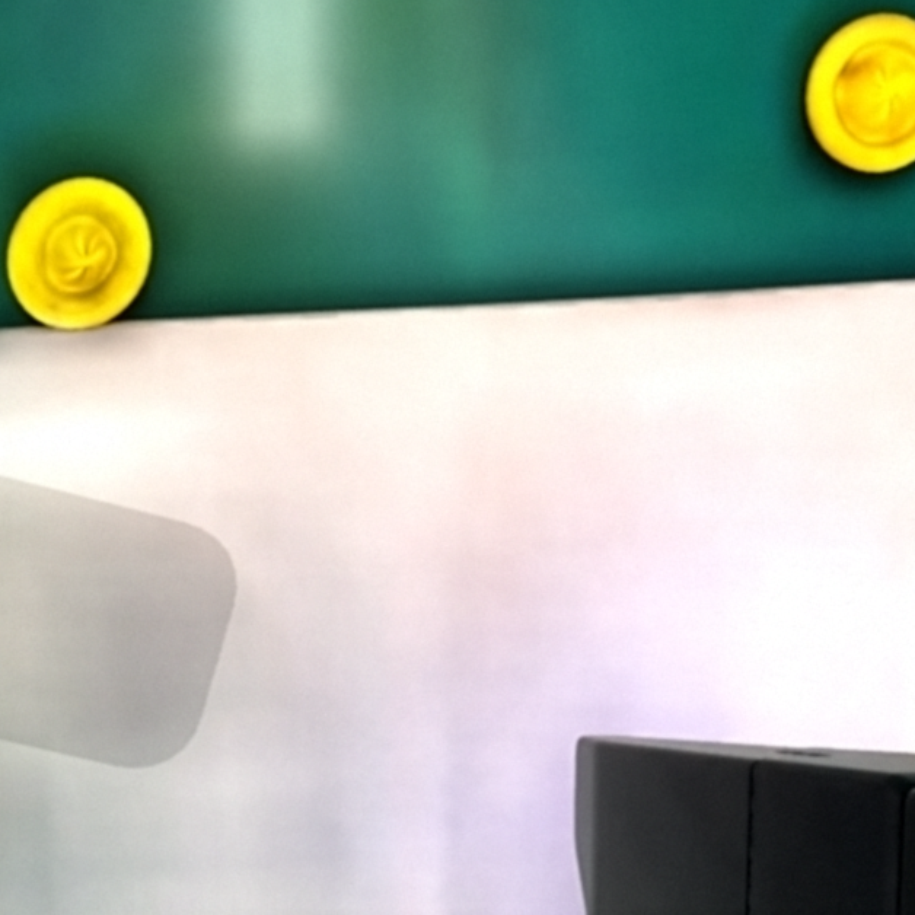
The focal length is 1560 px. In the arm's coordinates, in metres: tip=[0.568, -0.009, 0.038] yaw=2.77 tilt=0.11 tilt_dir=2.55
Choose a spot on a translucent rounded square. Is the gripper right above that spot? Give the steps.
Translucent rounded square: at (5, 653)
Going straight down, the gripper lands at: (268, 557)
Offset right in the picture: about -0.036 m
Offset up in the picture: about -0.012 m
Picture right, in the arm's axes = (cos(yaw), sin(yaw)) = (cos(2.77), sin(2.77)) = (-0.932, 0.363)
Picture up, in the arm's axes = (-sin(yaw), cos(yaw)) = (-0.363, -0.932)
Move = offset right * picture right + offset up * picture up = -0.036 * (-0.932, 0.363) + (-0.012) * (-0.363, -0.932) = (0.038, -0.002) m
Target = tip + move = (0.568, -0.009) + (0.038, -0.002) = (0.606, -0.011) m
Length of the move = sqrt(0.038^2 + (-0.002)^2) = 0.038 m
Lined up (within 0.02 m)? 0.038 >= 0.02, so no
